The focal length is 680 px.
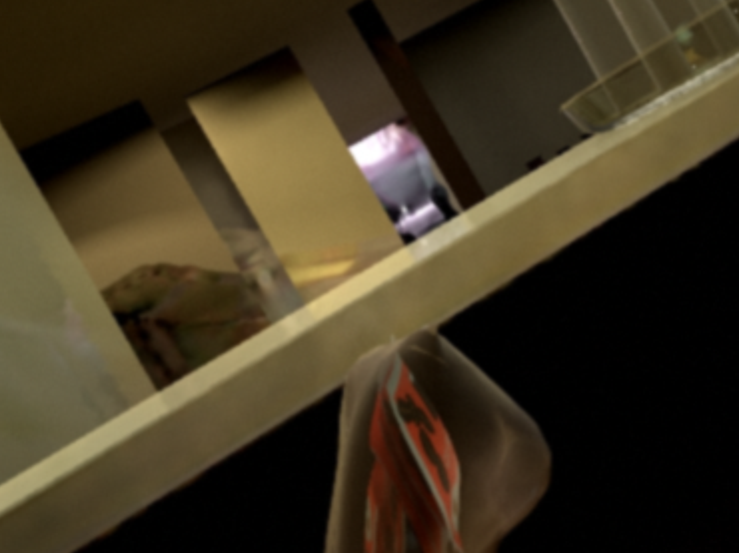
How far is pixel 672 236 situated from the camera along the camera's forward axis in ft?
1.960

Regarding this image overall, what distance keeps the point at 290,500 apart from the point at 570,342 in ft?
0.875

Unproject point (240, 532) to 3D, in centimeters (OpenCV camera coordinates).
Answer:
(-9.8, 19.8, 56.4)

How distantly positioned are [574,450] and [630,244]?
7.36 inches

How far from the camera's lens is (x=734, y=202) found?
60.3cm

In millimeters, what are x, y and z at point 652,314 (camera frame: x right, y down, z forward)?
(255, 33, 595)

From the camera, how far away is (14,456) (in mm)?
830

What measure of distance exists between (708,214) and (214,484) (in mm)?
486

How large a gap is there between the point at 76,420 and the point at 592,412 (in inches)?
30.38

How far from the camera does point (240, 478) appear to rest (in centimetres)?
56.4

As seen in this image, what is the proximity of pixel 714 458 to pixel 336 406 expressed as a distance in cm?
28.9

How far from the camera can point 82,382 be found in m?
1.151

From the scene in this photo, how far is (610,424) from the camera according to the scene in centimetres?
59.1

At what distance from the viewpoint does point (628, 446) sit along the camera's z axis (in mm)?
576

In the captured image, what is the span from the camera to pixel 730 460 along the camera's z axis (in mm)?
472

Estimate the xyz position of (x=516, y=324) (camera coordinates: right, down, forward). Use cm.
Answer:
(12.9, 4.0, 58.4)

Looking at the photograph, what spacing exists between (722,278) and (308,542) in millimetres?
426

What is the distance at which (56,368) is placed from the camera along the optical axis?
1082mm
